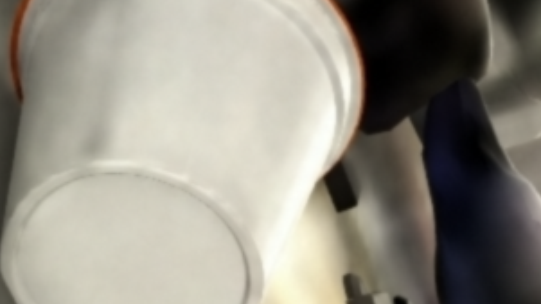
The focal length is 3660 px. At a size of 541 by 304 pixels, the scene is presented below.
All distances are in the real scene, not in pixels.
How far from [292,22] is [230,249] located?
0.038 m

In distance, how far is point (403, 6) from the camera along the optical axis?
1.336m

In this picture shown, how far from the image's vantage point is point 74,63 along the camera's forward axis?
487 millimetres

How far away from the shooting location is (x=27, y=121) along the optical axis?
0.489 meters

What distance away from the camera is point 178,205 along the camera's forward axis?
0.473m

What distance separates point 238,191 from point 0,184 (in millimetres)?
40

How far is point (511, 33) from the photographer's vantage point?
1522mm

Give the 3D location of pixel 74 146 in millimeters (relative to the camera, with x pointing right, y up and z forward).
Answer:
(-25, 1, 473)

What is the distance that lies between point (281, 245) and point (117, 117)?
2.9cm

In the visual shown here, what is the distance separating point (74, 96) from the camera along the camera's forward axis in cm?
48.1

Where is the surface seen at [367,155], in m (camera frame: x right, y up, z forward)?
(0.039, -0.001, 1.477)

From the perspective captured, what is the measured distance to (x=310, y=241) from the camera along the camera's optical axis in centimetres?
128.9

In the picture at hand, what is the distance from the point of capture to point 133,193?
0.472 meters

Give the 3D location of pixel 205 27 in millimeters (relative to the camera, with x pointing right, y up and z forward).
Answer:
(-9, 17, 488)

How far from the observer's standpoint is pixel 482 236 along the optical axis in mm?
1356

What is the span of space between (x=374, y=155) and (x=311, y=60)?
99.7cm
